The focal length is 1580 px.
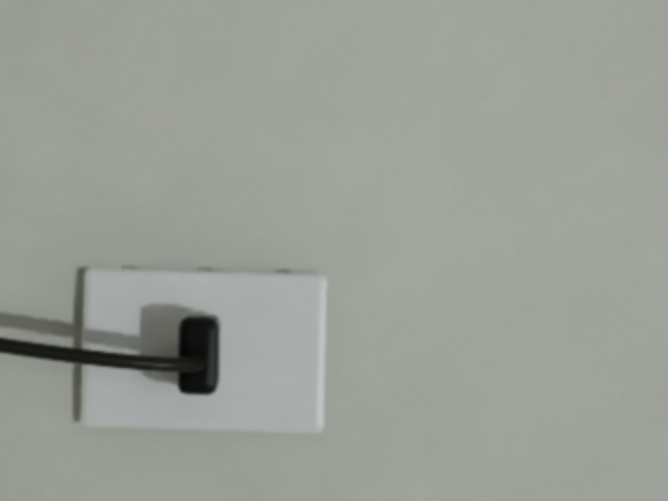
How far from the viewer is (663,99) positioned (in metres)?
0.750

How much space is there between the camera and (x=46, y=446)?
29.63 inches

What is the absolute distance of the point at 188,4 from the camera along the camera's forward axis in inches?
29.35

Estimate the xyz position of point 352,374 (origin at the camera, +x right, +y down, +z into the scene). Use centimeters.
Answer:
(0.8, 5.9, 75.3)

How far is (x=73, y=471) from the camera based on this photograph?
0.753 meters

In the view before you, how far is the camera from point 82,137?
2.451 feet

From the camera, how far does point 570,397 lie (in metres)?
0.755

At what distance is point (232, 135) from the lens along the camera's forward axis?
74.8 centimetres

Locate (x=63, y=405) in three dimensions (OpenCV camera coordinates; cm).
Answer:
(-12.9, 7.4, 75.2)

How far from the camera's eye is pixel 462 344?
2.470ft

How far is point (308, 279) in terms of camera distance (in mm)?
743

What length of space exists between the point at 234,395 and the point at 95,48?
17.7 centimetres

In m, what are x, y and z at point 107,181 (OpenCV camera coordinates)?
(-0.108, -0.033, 0.748)
